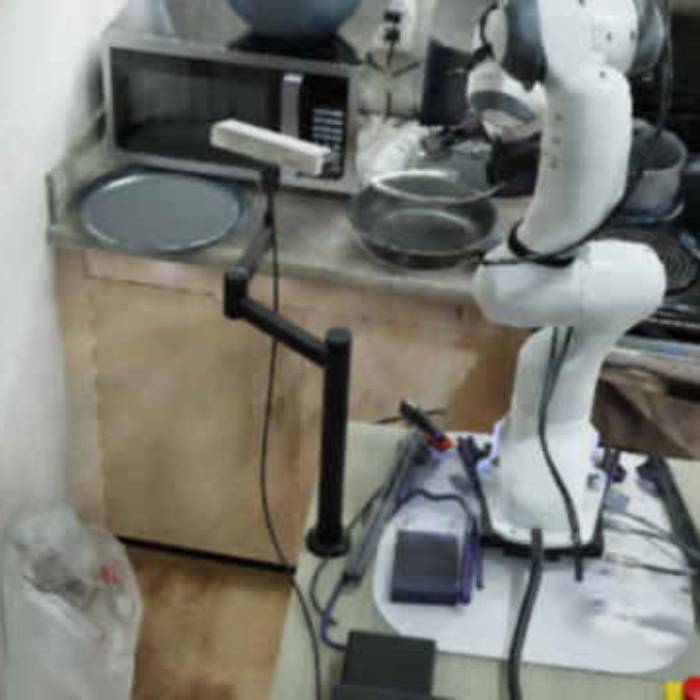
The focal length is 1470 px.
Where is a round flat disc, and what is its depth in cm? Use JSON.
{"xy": [177, 220], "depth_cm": 266.0}
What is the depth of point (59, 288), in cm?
273.7
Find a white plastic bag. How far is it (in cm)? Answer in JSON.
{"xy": [51, 570], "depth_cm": 269.8}
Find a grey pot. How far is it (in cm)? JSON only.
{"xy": [660, 189], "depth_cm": 260.9}
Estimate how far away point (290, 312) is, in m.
2.662
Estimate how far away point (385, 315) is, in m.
2.626
